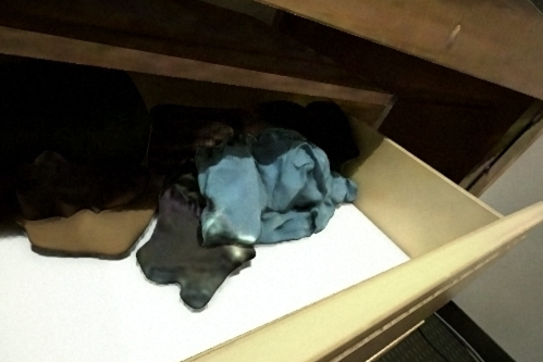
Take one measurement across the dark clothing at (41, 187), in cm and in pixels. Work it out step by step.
Physical span ≈ 7.0 cm
Edge pixels: (41, 219), (43, 152)
Span in pixels = √((43 - 41)² + (219 - 152)²) = 67 px
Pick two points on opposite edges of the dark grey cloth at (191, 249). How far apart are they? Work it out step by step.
Physical span ≈ 12.4 cm
Edge pixels: (159, 200), (217, 288)
Span in pixels = √((217 - 159)² + (288 - 200)²) = 105 px
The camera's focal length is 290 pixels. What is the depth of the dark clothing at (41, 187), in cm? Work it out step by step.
Distance = focal length · physical span / span in pixels = 290 · 7.0 / 67 = 30.3 cm
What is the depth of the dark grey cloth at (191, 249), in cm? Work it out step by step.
Distance = focal length · physical span / span in pixels = 290 · 12.4 / 105 = 34.2 cm
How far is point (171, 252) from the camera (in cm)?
32.5
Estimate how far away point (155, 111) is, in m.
0.47
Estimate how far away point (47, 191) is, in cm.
29.7
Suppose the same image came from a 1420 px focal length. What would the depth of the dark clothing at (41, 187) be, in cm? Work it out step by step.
Distance = focal length · physical span / span in pixels = 1420 · 7.0 / 67 = 148.4 cm
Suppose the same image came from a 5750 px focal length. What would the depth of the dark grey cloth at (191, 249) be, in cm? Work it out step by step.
Distance = focal length · physical span / span in pixels = 5750 · 12.4 / 105 = 679.0 cm
